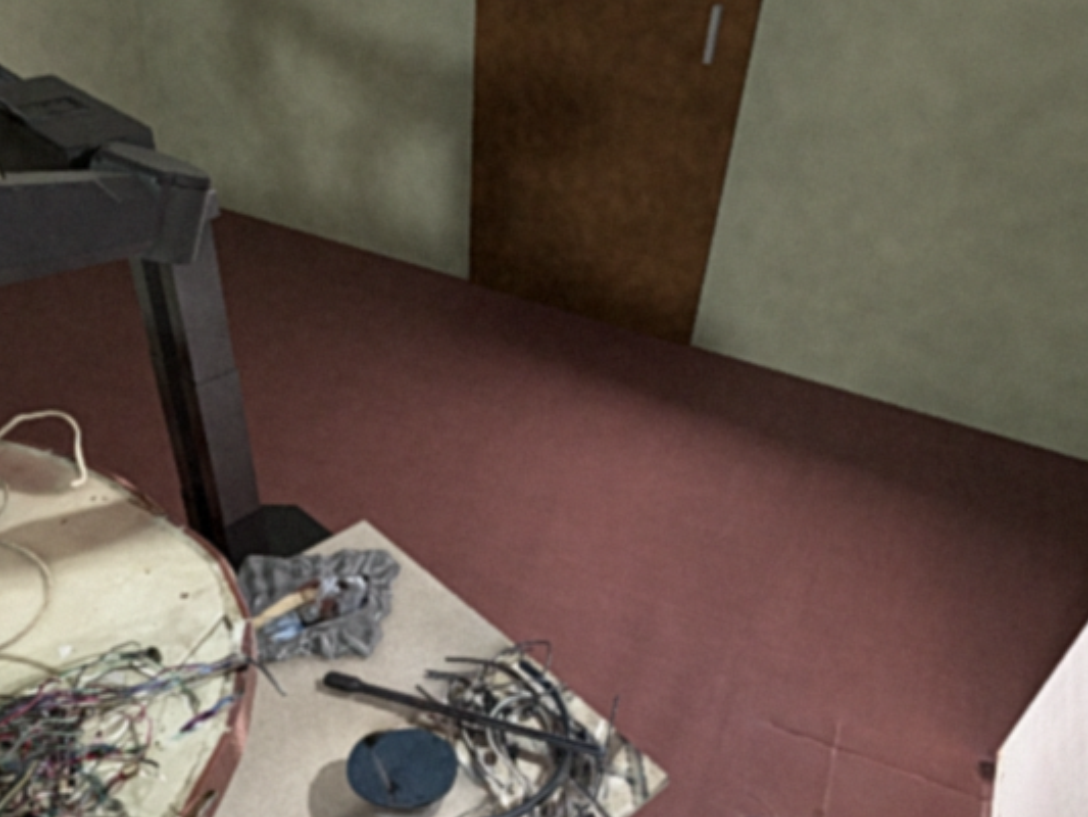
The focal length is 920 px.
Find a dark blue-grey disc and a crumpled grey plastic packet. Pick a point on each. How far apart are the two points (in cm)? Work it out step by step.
Dark blue-grey disc: at (384, 769), depth: about 97.0 cm
Crumpled grey plastic packet: at (325, 621), depth: about 117.0 cm
Gap across the image: about 16.8 cm
Depth gap = 117.0 - 97.0 = 20.0 cm
Total distance = sqrt(gap across the image^2 + depth gap^2) = sqrt(16.8^2 + 20.0^2) = 26.1 cm
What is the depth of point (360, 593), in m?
1.215
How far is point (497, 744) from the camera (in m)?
1.036
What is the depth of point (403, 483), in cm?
267.1
